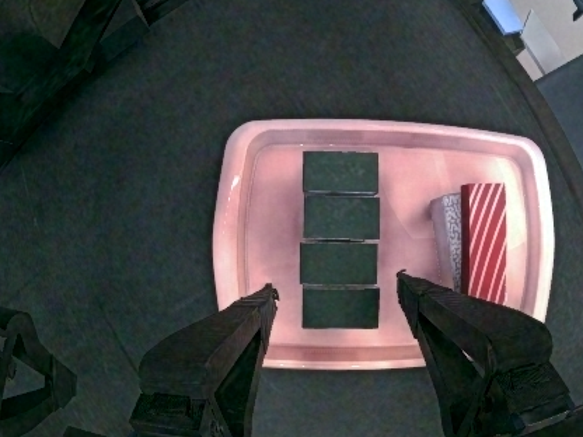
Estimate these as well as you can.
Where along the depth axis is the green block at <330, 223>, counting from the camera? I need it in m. about 0.157 meters
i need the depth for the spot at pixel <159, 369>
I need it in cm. about 7.2 centimeters
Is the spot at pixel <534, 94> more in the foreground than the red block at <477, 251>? no
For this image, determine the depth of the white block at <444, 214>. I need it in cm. about 16.8 centimeters
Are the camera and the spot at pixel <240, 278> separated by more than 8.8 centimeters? yes
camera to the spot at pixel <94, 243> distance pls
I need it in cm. about 20.9 centimeters
